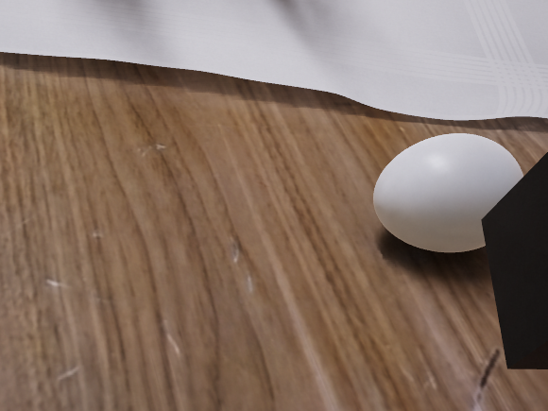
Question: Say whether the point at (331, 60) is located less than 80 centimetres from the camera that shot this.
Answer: yes

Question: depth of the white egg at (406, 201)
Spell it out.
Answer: thirty-nine centimetres

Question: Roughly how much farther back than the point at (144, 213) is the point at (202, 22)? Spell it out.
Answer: twelve centimetres

